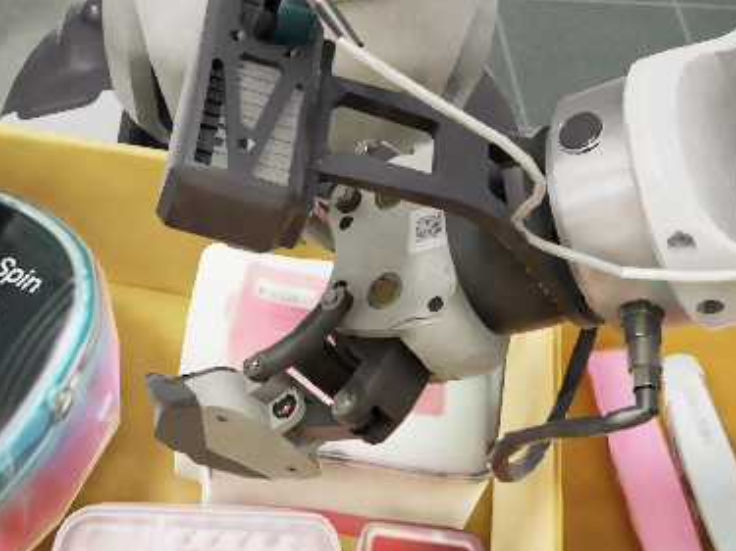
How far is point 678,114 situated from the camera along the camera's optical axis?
330 mm

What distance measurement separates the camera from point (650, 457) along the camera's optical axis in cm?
58.4

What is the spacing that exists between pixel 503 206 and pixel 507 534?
23.1 cm

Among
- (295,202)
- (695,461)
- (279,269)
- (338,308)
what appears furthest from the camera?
(695,461)

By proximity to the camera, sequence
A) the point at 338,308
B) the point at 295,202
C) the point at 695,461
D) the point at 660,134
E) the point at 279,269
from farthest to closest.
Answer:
the point at 695,461, the point at 279,269, the point at 338,308, the point at 660,134, the point at 295,202

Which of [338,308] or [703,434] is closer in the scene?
[338,308]

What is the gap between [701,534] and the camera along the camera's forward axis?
1.868ft

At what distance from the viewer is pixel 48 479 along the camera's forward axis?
466mm

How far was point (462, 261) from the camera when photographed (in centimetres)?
35.8

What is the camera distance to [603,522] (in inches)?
22.26

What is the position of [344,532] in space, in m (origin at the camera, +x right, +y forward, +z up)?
(-0.011, 0.538, -0.117)

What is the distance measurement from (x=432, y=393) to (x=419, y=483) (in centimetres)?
3.9

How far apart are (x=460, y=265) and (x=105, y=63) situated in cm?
101.4

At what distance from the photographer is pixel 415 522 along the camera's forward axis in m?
0.510

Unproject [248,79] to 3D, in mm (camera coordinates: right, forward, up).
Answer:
(-31, 310, 51)

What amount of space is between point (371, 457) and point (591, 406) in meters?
0.165

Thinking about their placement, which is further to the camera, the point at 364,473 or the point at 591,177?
the point at 364,473

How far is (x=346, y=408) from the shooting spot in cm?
36.3

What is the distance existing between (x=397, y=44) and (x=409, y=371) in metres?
0.308

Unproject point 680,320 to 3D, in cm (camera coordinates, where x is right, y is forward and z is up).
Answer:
(8.9, 34.4, -1.3)

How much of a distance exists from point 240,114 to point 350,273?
97 mm

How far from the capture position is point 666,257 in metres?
0.320

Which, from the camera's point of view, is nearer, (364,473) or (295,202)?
(295,202)
